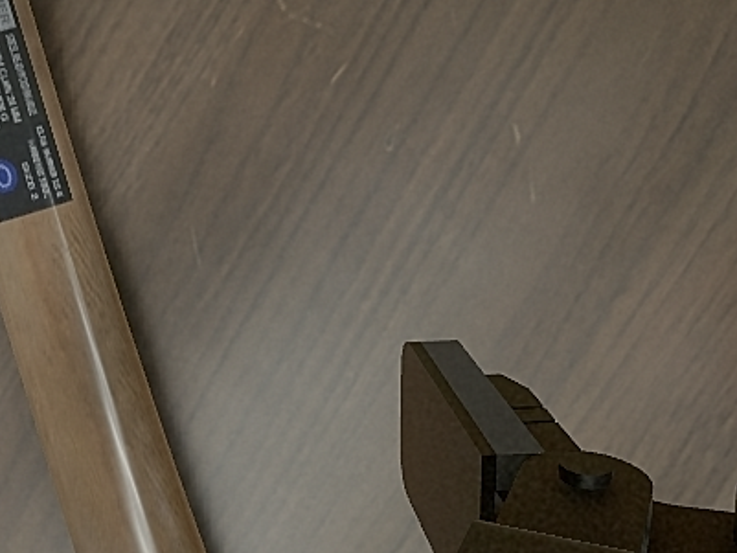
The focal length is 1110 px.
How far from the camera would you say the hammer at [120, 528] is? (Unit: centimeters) About 30.2 cm
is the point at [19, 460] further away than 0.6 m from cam No
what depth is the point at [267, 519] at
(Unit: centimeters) About 33.5 cm
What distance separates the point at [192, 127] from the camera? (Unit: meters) About 0.317 m
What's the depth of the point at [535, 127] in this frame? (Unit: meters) About 0.328 m
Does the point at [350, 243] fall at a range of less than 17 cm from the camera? No
